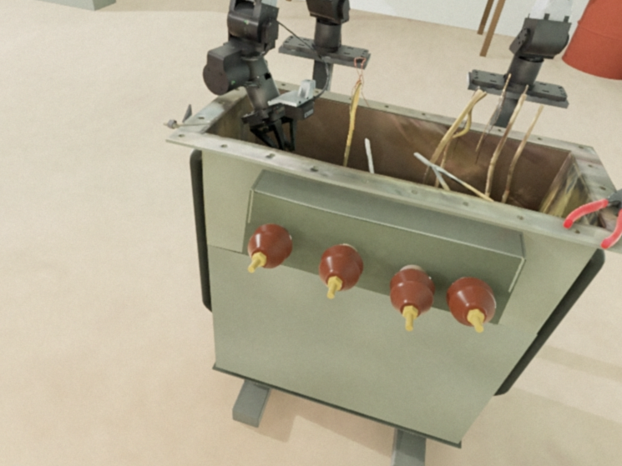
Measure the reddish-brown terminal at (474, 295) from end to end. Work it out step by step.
Real size: about 7.1 cm
Edges: (458, 321), (484, 281)
Size in the image = sqrt((484 - 458)^2 + (321 - 281)^2) = 48 px
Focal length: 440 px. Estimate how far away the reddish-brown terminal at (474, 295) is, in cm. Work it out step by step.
Distance = focal length * real size / size in the image = 440 * 7.1 / 48 = 65.1 cm
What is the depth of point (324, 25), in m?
0.97
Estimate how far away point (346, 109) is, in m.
0.92
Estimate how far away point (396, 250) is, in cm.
68.4
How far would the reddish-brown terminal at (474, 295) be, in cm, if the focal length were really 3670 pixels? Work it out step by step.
Distance = focal length * real size / size in the image = 3670 * 7.1 / 48 = 542.9 cm
